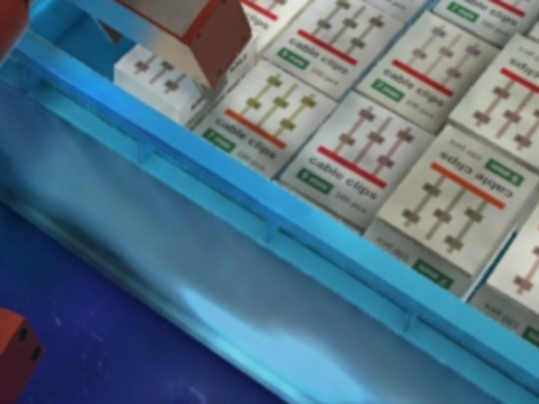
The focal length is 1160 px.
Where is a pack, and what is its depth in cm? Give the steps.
Position in the image: (472, 221)
Edge pixels: (411, 168), (507, 230)
Apparent span = sqrt((507 - 411)^2 + (230 - 168)^2) = 114 px
Real span ≈ 6.9 cm
Distance from the camera = focal length * real span / apparent span = 1160 * 6.9 / 114 = 70.2 cm
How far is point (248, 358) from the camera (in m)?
0.741
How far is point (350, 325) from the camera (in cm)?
62.1
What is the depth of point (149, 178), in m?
0.655
